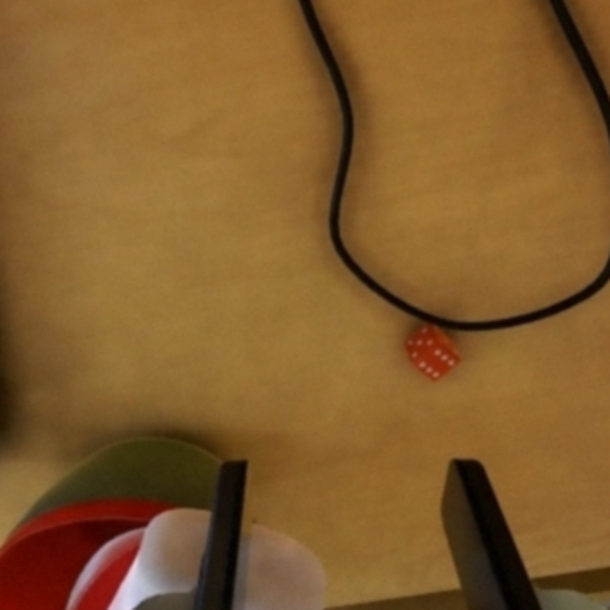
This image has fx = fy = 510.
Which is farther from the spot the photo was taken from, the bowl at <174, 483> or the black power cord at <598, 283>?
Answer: bowl
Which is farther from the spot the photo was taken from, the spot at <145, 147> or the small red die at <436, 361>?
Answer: small red die at <436, 361>
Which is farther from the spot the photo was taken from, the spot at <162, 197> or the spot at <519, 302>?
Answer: spot at <519, 302>
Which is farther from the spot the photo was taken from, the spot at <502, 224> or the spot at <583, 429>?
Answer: spot at <583, 429>
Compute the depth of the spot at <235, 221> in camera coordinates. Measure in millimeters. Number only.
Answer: 185
